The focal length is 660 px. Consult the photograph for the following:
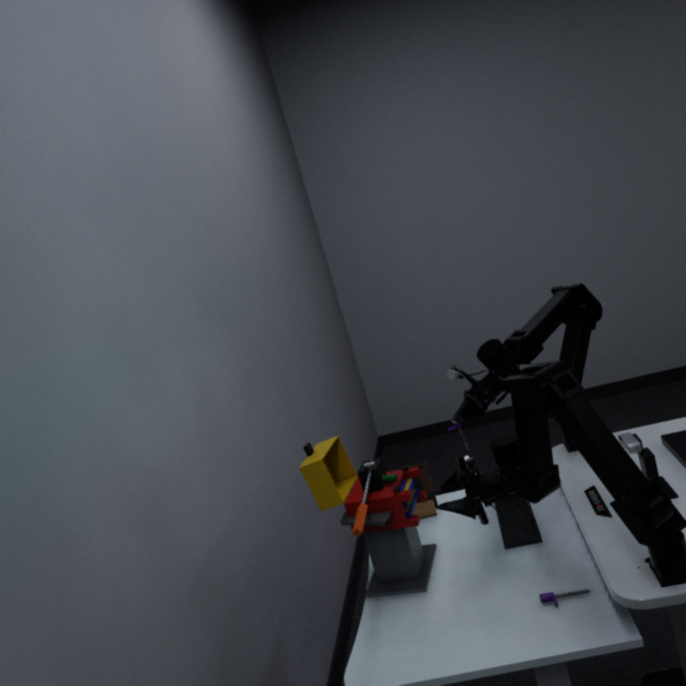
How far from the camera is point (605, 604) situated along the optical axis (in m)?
1.209

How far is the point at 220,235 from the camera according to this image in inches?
87.32

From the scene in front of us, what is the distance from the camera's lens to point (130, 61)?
1846 millimetres

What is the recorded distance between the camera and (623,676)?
1912 mm

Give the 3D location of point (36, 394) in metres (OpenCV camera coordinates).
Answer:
(-0.510, 0.085, 1.093)

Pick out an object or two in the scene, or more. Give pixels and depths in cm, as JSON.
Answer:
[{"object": "rig", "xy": [410, 564], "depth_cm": 144.8}]

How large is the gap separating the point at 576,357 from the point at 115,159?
4.093 ft

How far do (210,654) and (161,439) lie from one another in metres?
0.480

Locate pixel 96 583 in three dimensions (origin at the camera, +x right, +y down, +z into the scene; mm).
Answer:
(-421, 410, 1120)

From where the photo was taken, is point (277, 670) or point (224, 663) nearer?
point (224, 663)

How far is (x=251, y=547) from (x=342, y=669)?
2.570ft

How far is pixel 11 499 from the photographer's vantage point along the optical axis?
977 millimetres

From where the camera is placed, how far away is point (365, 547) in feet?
10.136

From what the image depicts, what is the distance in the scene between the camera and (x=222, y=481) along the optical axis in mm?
1732

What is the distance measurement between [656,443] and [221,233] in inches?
57.87

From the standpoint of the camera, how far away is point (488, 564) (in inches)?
56.81

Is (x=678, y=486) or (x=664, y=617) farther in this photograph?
(x=664, y=617)

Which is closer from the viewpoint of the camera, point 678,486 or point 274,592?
point 678,486
